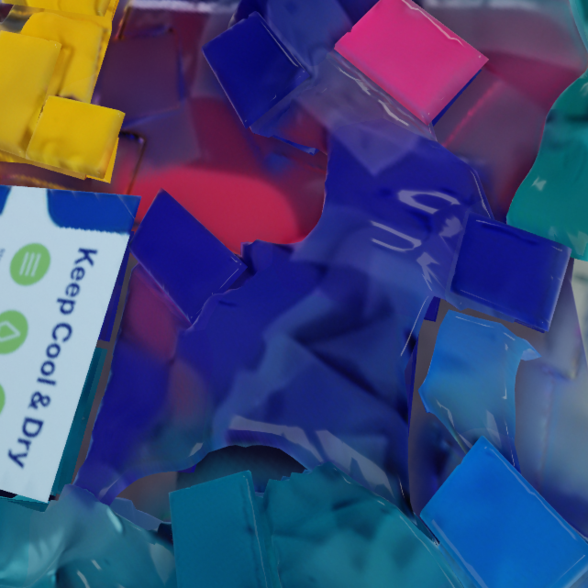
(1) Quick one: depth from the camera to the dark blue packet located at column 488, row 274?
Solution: Roughly 267 millimeters.
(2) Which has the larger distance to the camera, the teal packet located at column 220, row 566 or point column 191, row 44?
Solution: I think point column 191, row 44.
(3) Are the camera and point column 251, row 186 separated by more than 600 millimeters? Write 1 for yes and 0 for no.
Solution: 0
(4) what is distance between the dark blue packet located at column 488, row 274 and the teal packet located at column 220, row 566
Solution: About 152 millimeters, straight-line.
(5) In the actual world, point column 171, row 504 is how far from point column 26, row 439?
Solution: Just about 77 millimeters.
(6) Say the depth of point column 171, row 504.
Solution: The depth is 289 millimeters.
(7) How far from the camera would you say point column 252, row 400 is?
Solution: It's roughly 283 millimeters from the lens.
